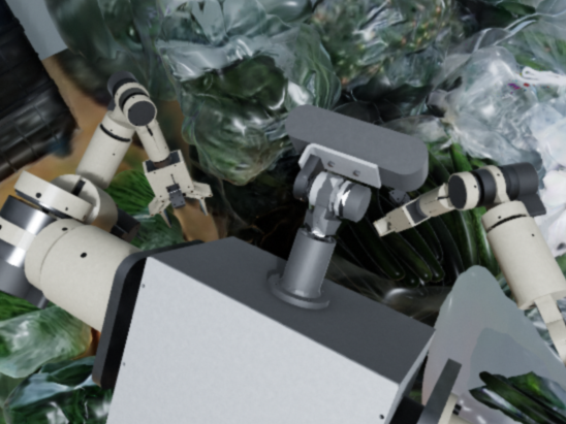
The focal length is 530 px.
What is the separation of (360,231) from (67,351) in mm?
1039

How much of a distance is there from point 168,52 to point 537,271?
1097 mm

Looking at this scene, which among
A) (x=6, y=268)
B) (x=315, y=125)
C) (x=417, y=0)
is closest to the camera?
(x=315, y=125)

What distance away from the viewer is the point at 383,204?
120.5 centimetres

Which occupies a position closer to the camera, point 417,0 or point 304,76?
point 304,76

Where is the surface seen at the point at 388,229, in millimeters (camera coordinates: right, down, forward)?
(208, 35, 1049)

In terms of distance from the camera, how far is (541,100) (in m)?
1.24

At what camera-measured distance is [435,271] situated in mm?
1120

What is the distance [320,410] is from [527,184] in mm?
506

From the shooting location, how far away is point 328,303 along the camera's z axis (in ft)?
1.90

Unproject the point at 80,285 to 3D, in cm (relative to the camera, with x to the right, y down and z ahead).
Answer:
(-25.3, 9.1, 64.7)

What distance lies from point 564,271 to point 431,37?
0.84 meters

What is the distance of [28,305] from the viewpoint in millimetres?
1564

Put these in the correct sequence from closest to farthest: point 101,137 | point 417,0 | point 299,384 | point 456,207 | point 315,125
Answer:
point 299,384 < point 315,125 < point 456,207 < point 101,137 < point 417,0

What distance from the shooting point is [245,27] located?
1.45 meters

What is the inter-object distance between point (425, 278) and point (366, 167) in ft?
1.98

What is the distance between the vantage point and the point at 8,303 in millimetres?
1565

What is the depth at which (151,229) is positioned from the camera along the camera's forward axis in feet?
5.51

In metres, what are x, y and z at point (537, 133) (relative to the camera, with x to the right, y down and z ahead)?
(0.577, -0.178, 1.226)

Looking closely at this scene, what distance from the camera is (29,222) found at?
2.348ft

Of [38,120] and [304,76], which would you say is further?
[38,120]

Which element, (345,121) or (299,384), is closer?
(299,384)

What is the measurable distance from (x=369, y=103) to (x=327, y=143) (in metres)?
1.12
